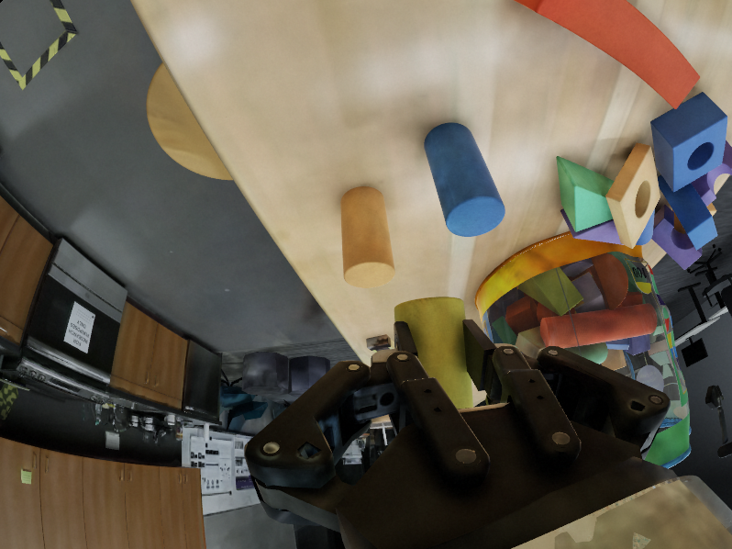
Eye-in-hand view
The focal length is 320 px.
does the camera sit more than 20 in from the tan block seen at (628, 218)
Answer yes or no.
no
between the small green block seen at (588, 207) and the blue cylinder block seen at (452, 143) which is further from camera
the small green block
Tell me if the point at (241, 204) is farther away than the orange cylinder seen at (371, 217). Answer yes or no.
yes
